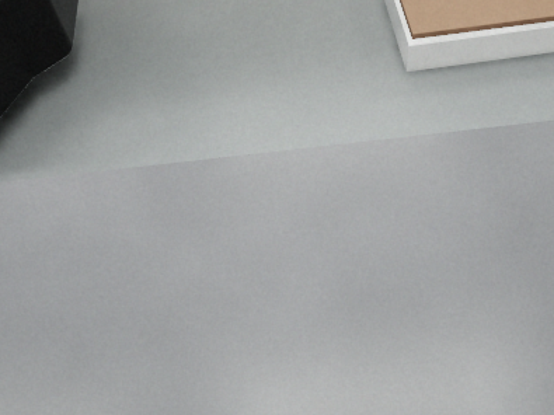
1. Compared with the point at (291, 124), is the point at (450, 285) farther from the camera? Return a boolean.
False
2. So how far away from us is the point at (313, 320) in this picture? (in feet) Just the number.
4.0
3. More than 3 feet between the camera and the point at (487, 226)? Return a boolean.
True
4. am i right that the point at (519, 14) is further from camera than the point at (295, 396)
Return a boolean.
True
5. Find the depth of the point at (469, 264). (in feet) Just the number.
4.1
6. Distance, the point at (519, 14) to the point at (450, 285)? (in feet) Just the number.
2.4
